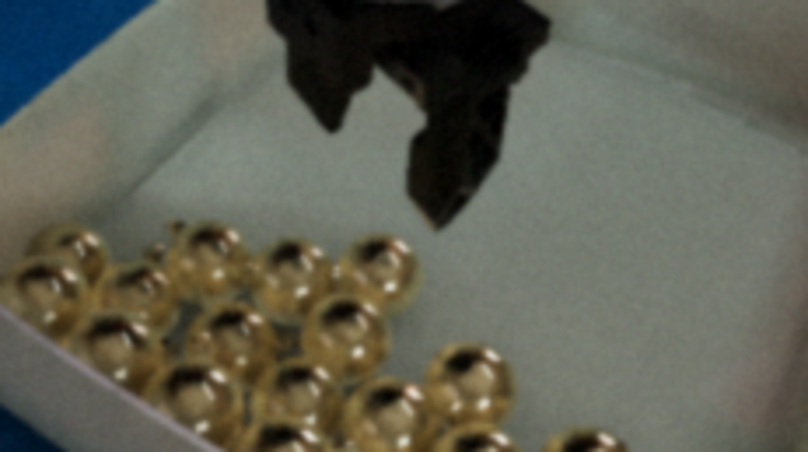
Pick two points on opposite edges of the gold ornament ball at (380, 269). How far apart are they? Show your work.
True span ~ 3.0 cm
Endpoints: (343, 251), (419, 289)
Span in pixels = sqrt((419 - 343)**2 + (289 - 251)**2) = 85 px
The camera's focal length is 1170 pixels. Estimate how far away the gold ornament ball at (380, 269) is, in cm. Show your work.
Distance = focal length * true span / span in pixels = 1170 * 3.0 / 85 = 41.3 cm
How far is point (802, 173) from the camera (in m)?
0.480
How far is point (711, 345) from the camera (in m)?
0.418
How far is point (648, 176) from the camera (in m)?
0.477
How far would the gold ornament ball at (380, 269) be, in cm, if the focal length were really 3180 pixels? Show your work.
Distance = focal length * true span / span in pixels = 3180 * 3.0 / 85 = 112.2 cm
